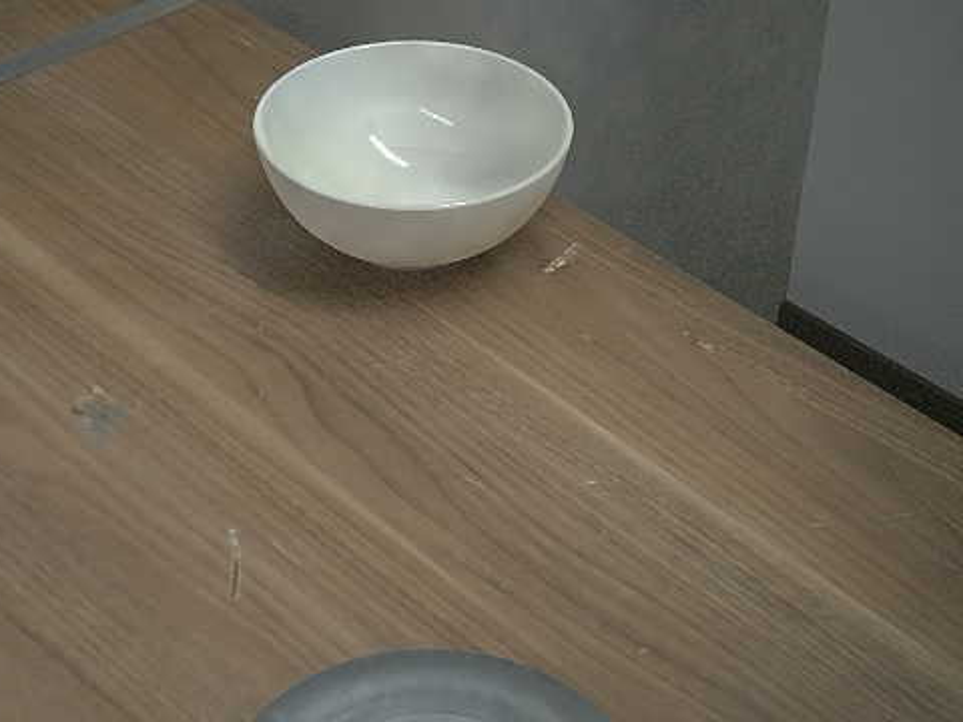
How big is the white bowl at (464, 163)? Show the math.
Actual span ~ 13.4 cm
Opposite edges: (259, 155), (565, 155)
Span in pixels = 565 - 259 = 306 px
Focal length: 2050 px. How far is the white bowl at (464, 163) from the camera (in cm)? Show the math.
Depth = focal length * actual span / span in pixels = 2050 * 13.4 / 306 = 89.8 cm
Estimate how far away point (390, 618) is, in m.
0.767
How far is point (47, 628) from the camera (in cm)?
76.6
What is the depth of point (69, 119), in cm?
105.1
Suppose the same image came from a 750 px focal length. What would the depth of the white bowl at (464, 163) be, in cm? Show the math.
Depth = focal length * actual span / span in pixels = 750 * 13.4 / 306 = 32.8 cm
